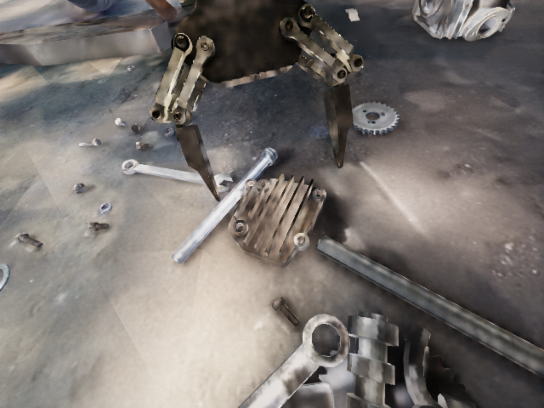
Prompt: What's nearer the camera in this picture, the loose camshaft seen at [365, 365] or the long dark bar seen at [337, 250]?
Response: the loose camshaft

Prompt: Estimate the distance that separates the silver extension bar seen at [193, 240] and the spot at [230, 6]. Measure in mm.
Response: 176 millimeters

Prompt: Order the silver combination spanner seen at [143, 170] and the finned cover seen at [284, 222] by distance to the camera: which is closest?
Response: the finned cover

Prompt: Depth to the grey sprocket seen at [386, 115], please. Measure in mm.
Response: 295 millimeters

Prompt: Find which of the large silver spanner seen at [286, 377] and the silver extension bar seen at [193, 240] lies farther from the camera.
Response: the silver extension bar

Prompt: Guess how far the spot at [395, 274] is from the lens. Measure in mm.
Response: 179 millimeters

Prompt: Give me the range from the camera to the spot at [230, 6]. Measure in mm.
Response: 142 millimeters

